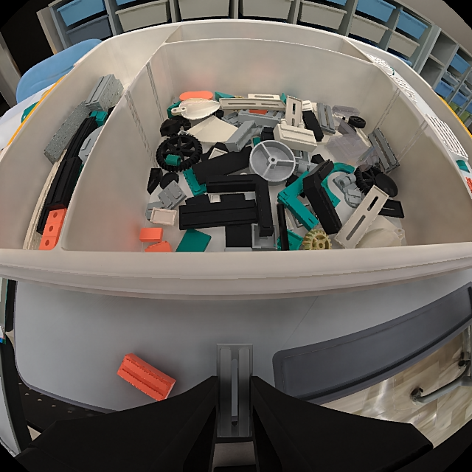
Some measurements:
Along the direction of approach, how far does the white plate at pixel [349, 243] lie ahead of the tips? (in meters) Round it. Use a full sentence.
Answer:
The white plate at pixel [349, 243] lies ahead of the gripper tips, along the gripper axis, by 0.05 meters.
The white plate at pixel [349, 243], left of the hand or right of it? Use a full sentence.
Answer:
To bring the tool in line with the white plate at pixel [349, 243], nudge it right.
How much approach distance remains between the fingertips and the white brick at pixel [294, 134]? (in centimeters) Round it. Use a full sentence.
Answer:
Looking down the gripper's axis, the fingertips are behind the white brick at pixel [294, 134] by 5 centimeters.
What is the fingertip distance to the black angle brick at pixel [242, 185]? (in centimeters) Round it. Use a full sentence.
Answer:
The black angle brick at pixel [242, 185] sits 11 centimeters from the gripper's fingertips.
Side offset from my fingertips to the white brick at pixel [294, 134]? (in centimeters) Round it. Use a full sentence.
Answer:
The sideways correction needed to align the end effector with the white brick at pixel [294, 134] is 4 centimeters right.
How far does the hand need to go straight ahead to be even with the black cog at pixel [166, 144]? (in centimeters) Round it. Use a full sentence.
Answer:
The fingertips would come level with the black cog at pixel [166, 144] after a forward move of 7 centimeters.
